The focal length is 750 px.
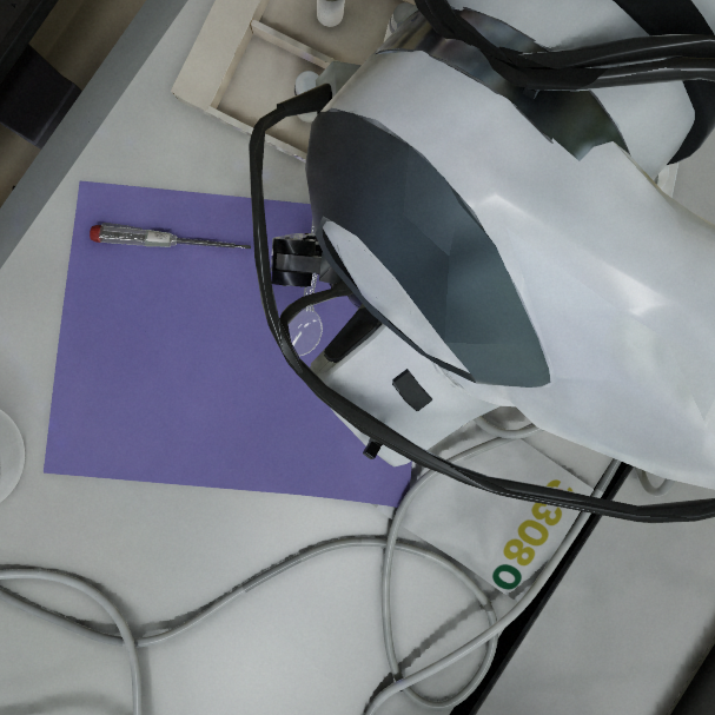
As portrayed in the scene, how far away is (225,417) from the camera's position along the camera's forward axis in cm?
67.1

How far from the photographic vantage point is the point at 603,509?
296 mm

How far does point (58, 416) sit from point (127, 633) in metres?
0.192

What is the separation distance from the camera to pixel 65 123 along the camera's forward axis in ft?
2.150

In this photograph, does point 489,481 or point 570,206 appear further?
point 489,481

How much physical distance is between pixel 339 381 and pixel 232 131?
0.410m

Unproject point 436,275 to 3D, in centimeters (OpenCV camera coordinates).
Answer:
(2.2, -2.3, 20.6)

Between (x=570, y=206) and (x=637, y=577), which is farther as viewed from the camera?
(x=637, y=577)

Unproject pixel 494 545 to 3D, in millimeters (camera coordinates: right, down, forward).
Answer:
(120, 164, 687)

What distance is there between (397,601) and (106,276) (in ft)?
1.267

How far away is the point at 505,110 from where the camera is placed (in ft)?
0.631

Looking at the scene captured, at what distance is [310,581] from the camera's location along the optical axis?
686 millimetres

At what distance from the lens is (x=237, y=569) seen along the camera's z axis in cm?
68.2

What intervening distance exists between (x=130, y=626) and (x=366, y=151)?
59.5cm

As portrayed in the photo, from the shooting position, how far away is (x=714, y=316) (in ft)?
0.653

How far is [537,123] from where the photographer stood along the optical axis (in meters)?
0.194

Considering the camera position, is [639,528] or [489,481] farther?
[639,528]
